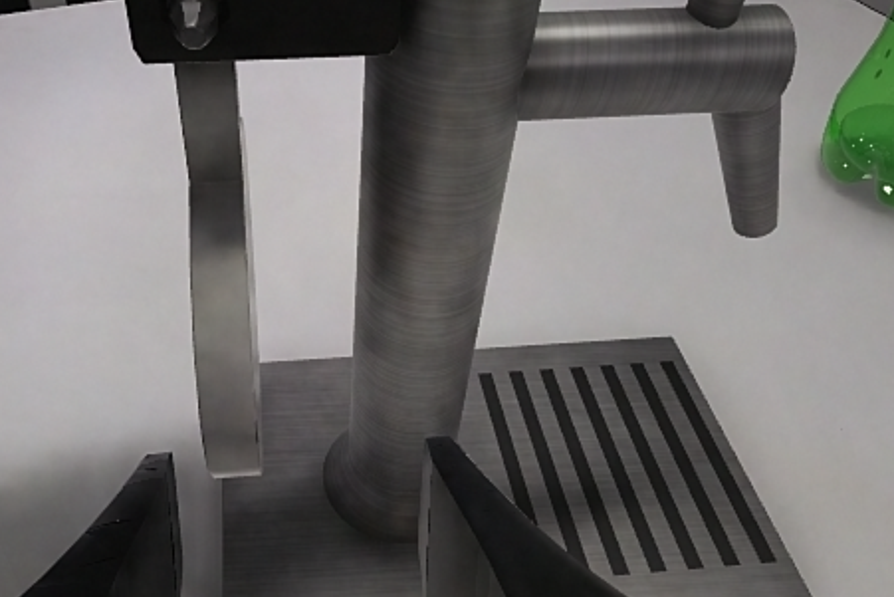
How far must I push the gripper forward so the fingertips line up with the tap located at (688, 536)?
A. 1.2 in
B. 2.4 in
B. 2.4 in

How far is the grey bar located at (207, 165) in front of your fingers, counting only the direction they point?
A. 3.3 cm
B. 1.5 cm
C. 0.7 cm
A. 3.3 cm

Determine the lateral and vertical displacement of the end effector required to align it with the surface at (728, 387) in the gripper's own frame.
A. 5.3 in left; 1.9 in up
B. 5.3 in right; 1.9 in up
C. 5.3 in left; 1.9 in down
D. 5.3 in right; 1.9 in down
D. 5.3 in right; 1.9 in down

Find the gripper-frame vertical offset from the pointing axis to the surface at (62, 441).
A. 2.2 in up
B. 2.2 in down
B. 2.2 in down

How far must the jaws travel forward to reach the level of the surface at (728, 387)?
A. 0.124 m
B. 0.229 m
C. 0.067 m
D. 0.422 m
A. 0.124 m

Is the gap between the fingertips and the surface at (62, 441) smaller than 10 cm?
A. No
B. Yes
A. No

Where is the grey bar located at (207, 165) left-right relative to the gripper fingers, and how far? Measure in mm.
14 mm left

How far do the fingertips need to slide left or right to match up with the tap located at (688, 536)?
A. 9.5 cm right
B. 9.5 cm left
A. 9.5 cm right

